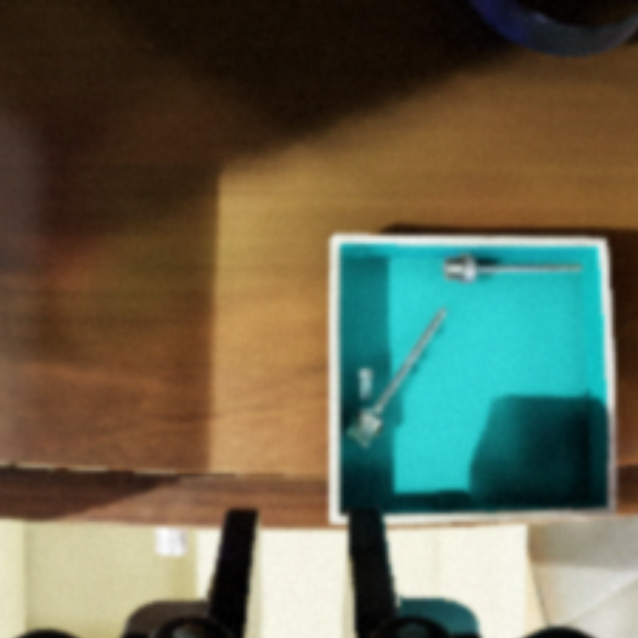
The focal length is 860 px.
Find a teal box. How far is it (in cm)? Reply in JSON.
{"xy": [508, 381], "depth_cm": 22.3}
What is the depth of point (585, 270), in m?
0.227
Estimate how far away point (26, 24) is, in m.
0.244
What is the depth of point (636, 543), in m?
1.135
